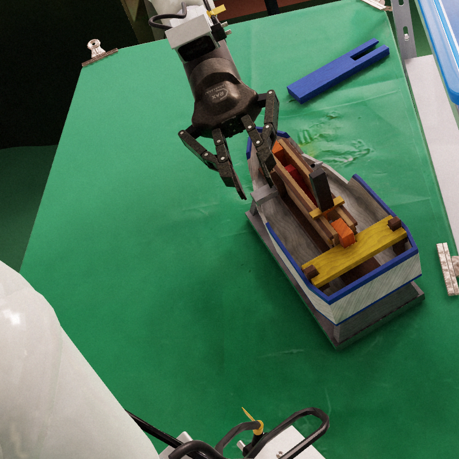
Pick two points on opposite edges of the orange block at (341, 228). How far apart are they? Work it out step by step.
Real span ≈ 3.0 cm
Endpoints: (336, 220), (350, 244)
Span in the image = √((350 - 336)² + (244 - 220)²) = 28 px
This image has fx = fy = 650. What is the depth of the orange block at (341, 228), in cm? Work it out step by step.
Depth = focal length · real span / span in the image = 650 · 3.0 / 28 = 69.6 cm
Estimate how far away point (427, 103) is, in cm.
116.1
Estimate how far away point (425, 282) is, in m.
0.774
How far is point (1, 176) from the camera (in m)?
2.321
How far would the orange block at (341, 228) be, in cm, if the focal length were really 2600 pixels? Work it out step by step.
Depth = focal length · real span / span in the image = 2600 · 3.0 / 28 = 278.6 cm
